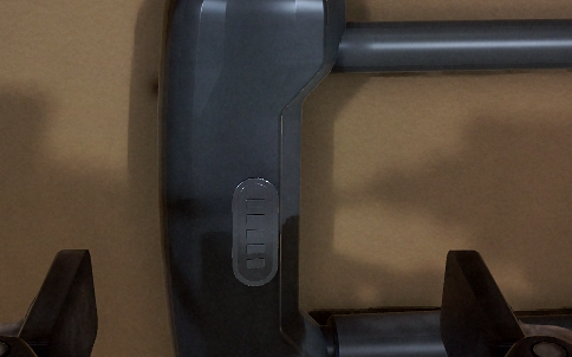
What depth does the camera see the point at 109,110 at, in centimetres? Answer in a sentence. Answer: The range from the camera to the point at 109,110 is 24.1 cm.
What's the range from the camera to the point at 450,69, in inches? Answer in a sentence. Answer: Looking through the camera, the point at 450,69 is about 8.8 in away.
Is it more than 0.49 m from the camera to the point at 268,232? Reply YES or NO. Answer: NO
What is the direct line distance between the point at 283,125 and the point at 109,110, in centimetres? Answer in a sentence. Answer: distance from the point at 283,125 to the point at 109,110 is roughly 6.1 cm
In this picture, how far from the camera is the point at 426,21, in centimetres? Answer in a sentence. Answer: The distance between the lens and the point at 426,21 is 22.1 cm.
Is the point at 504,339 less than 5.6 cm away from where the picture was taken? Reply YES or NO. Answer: NO
